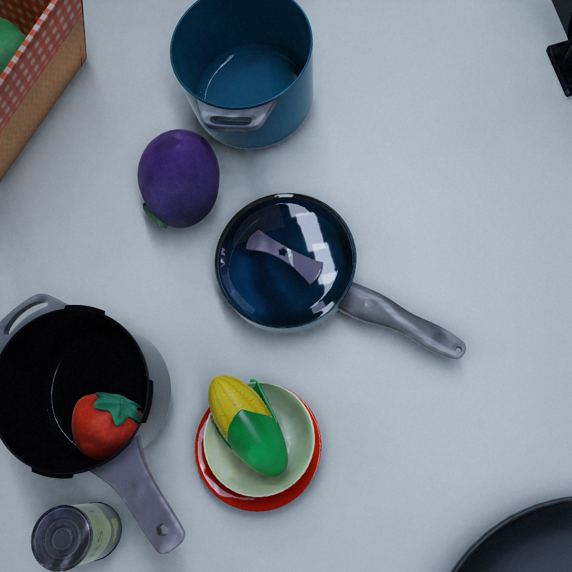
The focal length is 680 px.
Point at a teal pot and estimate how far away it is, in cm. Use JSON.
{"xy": [239, 53], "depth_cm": 62.6}
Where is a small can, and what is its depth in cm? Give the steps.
Pixel: (81, 534)
Edge pixels: (66, 505), (85, 563)
Apparent size = sqrt((85 - 66)^2 + (563 - 505)^2) = 61 px
True size: about 4.3 cm
Depth = focal length * true size / apparent size = 680 * 4.3 / 61 = 47.9 cm
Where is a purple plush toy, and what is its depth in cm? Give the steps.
Pixel: (171, 159)
Edge pixels: (178, 129), (178, 227)
Apparent size = 227 - 129 = 98 px
True size: about 7.9 cm
Depth = focal length * true size / apparent size = 680 * 7.9 / 98 = 54.8 cm
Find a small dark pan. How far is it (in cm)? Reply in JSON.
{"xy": [360, 306], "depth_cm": 52.9}
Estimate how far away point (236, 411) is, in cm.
47.6
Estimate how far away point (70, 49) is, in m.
0.601
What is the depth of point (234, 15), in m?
0.583
